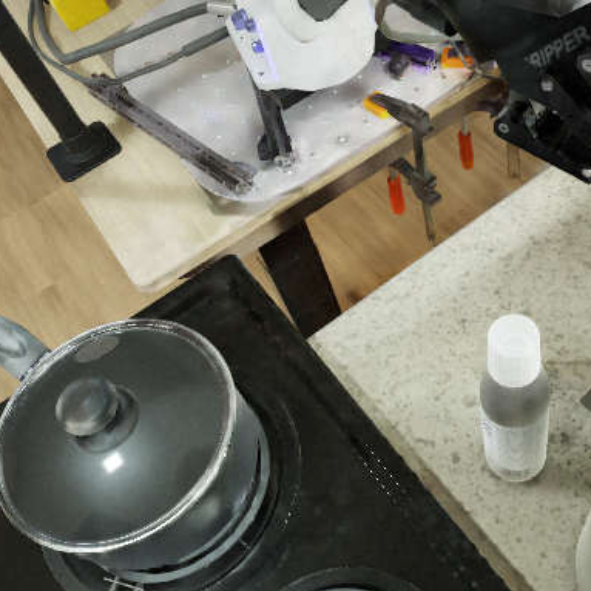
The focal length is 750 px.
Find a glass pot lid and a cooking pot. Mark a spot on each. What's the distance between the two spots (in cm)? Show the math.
Glass pot lid: pixel (88, 437), depth ~ 53.4 cm
Cooking pot: pixel (25, 358), depth ~ 61.1 cm
Gap across the image ~ 10.1 cm
Depth gap = 61.1 - 53.4 = 7.7 cm
Distance = sqrt(gap across the image**2 + depth gap**2) = sqrt(10.1**2 + 7.7**2) = 12.7 cm
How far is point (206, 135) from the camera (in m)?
0.988
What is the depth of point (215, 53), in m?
1.063
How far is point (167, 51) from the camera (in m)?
1.081
